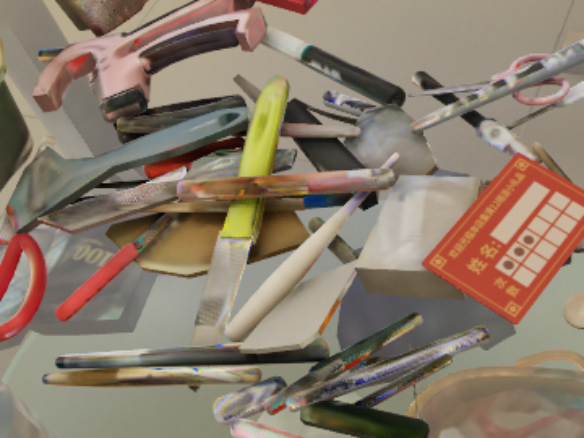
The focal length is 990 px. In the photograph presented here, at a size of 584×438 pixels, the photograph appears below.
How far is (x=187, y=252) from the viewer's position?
0.55 m

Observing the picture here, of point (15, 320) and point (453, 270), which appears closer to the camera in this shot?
point (453, 270)

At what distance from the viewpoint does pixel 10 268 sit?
0.58 meters

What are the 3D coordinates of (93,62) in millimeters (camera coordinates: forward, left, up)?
(679, 131, 104)

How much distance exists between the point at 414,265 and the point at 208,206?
133 millimetres

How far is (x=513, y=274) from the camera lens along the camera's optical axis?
46.5 centimetres

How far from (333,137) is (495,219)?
124 millimetres

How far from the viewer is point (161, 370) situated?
0.50 m

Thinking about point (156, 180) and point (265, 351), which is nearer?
point (265, 351)

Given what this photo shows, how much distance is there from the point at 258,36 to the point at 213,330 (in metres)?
0.21

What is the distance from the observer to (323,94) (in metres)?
0.60

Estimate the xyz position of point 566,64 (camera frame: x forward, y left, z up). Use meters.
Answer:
(0.550, -0.156, 0.088)

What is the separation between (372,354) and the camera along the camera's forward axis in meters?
0.48

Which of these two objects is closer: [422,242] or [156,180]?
[422,242]

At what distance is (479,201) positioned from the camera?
19.31 inches

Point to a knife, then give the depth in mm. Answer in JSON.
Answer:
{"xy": [214, 297], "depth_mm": 519}

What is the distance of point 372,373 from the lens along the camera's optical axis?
1.523 ft

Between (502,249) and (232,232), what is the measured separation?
5.72 inches
